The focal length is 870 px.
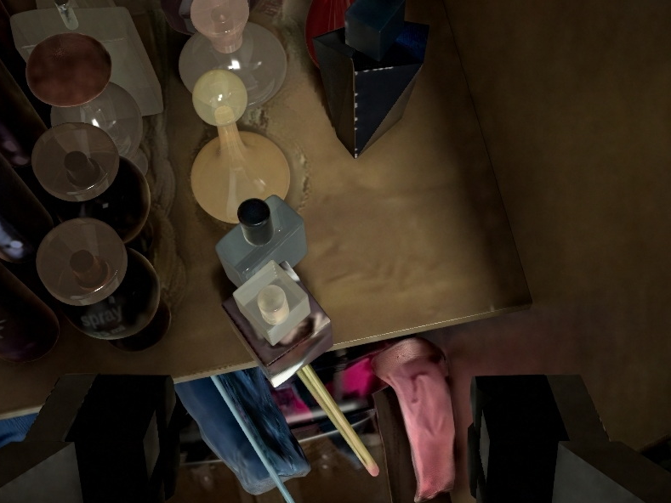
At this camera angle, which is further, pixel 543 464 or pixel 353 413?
pixel 353 413

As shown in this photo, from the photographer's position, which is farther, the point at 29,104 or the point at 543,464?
the point at 29,104

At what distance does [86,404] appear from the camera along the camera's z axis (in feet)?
0.365

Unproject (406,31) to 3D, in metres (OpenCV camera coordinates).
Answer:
(0.047, -0.146, 0.570)

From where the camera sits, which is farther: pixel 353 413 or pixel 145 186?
pixel 353 413

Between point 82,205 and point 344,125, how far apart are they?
20.2cm

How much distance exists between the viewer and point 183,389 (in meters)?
0.845

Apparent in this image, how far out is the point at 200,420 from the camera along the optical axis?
83.5 centimetres

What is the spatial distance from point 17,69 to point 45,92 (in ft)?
0.573

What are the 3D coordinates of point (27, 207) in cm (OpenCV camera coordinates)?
(-21.2, -3.0, 60.3)

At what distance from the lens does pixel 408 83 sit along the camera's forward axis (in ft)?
1.898

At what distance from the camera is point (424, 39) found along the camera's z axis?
0.566 meters

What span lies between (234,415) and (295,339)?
190mm

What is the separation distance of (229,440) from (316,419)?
387 millimetres

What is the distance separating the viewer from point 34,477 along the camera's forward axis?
0.100 metres

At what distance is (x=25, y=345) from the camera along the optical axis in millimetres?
590

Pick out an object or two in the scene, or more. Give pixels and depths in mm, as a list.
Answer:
- purple spray bottle (14, 319): 555 mm

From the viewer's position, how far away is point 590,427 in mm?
105
